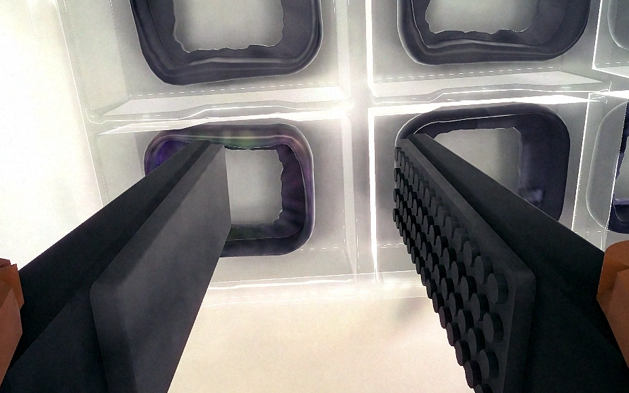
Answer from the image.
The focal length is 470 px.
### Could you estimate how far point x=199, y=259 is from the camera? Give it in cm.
Approx. 7.9 cm.

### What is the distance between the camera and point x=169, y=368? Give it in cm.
Approx. 6.1 cm.

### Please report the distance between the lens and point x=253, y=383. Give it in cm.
Approx. 19.7 cm.

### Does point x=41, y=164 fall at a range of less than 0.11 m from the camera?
No.

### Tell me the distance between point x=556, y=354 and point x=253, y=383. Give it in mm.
Approx. 173 mm.

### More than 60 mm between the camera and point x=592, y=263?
No.

